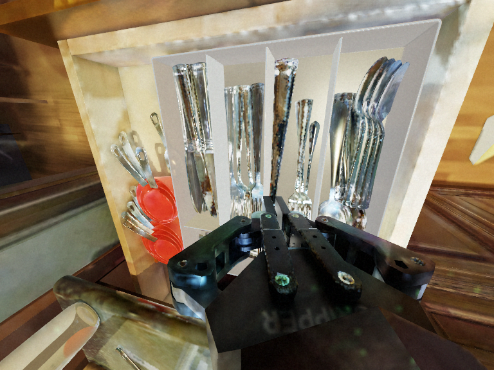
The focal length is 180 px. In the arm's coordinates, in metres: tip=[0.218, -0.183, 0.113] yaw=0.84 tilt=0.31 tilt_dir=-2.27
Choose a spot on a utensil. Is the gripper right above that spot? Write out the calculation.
Utensil: at (346, 98)
Where the gripper would land: (282, 174)
Offset right in the image ≈ 0.064 m
Offset up in the image ≈ 0.101 m
Image right, in the arm's axes = (cos(yaw), sin(yaw)) = (cos(0.84), sin(0.84)) = (0.667, 0.745)
Image up, in the arm's axes = (-sin(yaw), cos(yaw)) = (-0.745, 0.667)
Move = offset right · image right + offset up · image up = 0.064 · (0.667, 0.745) + 0.101 · (-0.745, 0.667) = (-0.033, 0.115) m
New position = tip + move = (0.218, -0.183) + (-0.033, 0.115) = (0.185, -0.068) m
Length of the move = √((-0.033)² + 0.115²) = 0.120 m
Lined up (within 0.02 m)? 0.120 ≥ 0.02, so no
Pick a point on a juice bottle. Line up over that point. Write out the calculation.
Juice bottle: at (73, 320)
Where the gripper would land: (282, 174)
Offset right in the image ≈ -0.261 m
Offset up in the image ≈ -0.193 m
Image right, in the arm's axes = (cos(yaw), sin(yaw)) = (cos(0.84), sin(0.84)) = (0.667, 0.745)
Image up, in the arm's axes = (-sin(yaw), cos(yaw)) = (-0.745, 0.667)
Move = offset right · image right + offset up · image up = -0.261 · (0.667, 0.745) + (-0.193) · (-0.745, 0.667) = (-0.030, -0.323) m
New position = tip + move = (0.218, -0.183) + (-0.030, -0.323) = (0.188, -0.506) m
Length of the move = √((-0.030)² + (-0.323)²) = 0.324 m
Lined up before moving (within 0.02 m)? 0.324 ≥ 0.02, so no
